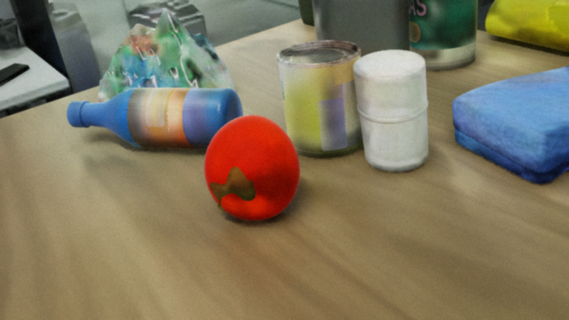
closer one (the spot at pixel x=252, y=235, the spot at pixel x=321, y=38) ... The spot at pixel x=252, y=235
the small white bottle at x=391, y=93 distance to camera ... 28.1 cm
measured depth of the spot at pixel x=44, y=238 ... 29.4 cm
